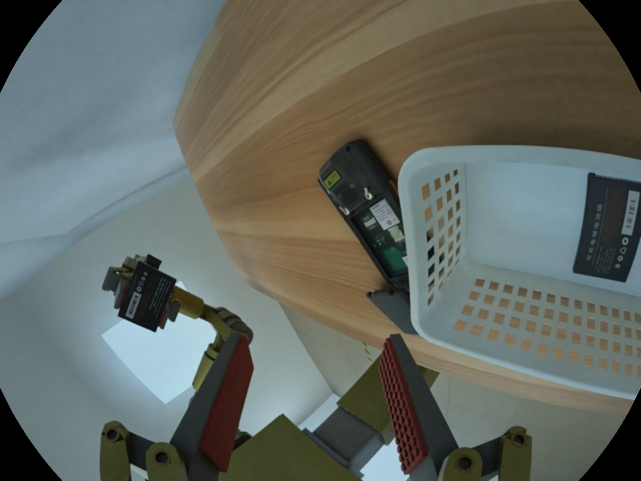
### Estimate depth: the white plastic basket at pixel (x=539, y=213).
~121mm

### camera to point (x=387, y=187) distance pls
~198mm

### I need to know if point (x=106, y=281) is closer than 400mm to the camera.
yes

